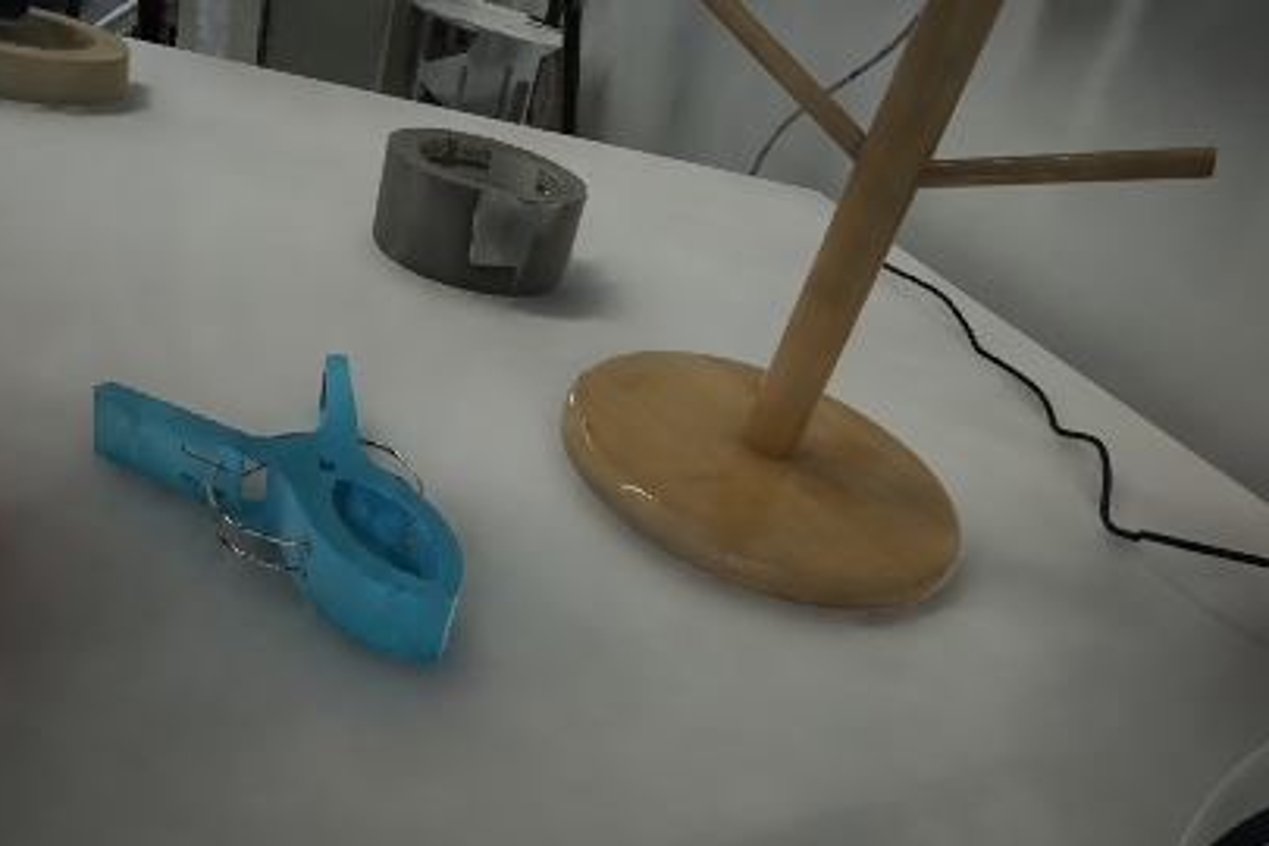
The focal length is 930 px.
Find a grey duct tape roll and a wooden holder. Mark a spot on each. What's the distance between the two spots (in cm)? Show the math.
Grey duct tape roll: at (531, 202), depth ≈ 42.9 cm
Wooden holder: at (775, 527), depth ≈ 31.3 cm
Difference across the image ≈ 17.0 cm
Depth difference = 42.9 − 31.3 = 11.6 cm
Straight-line distance = √(difference across the image² + depth difference²) = √(17.0² + 11.6²) = 20.6 cm
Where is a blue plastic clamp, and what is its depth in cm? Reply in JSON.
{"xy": [405, 606], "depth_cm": 22.5}
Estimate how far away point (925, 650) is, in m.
0.304
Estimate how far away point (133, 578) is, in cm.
23.1
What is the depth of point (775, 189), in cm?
86.2
